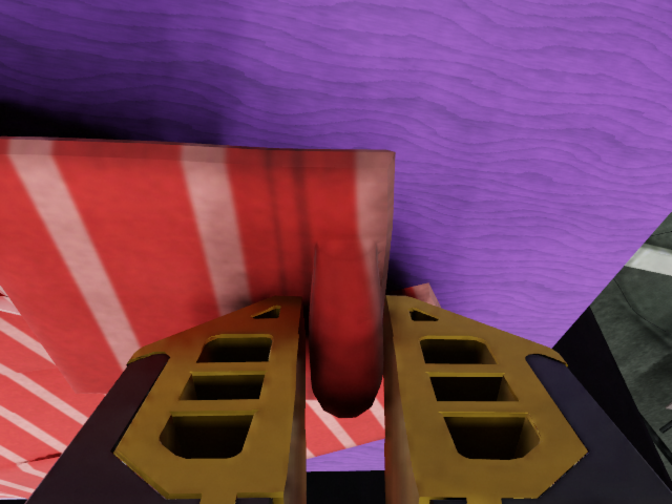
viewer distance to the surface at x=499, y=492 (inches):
2.6
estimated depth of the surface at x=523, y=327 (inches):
12.0
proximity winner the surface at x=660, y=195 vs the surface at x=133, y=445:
surface at x=133, y=445
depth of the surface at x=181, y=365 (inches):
3.7
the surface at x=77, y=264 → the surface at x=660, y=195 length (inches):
8.5
